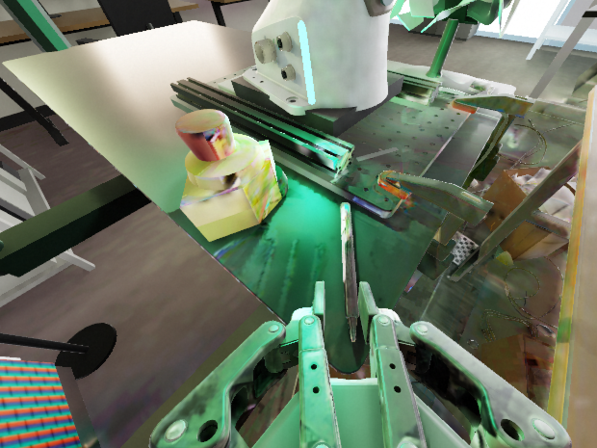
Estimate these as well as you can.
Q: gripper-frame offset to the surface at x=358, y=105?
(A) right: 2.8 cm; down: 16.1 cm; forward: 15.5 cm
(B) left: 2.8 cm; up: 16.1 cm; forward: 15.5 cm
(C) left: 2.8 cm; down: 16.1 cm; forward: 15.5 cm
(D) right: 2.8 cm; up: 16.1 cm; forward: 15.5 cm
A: (D)
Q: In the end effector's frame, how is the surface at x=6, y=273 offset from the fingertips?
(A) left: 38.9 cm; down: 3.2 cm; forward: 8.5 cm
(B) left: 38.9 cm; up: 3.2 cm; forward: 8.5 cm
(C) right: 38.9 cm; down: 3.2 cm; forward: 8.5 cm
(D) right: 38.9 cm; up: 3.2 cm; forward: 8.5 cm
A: (A)
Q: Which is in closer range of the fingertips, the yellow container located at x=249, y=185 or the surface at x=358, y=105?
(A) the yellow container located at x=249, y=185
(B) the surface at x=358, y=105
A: (A)
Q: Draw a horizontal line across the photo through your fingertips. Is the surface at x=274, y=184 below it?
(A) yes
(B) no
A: (B)
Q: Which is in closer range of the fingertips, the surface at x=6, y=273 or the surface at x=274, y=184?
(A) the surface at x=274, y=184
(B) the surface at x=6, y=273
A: (A)
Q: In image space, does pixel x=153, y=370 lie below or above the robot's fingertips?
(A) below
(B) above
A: (A)
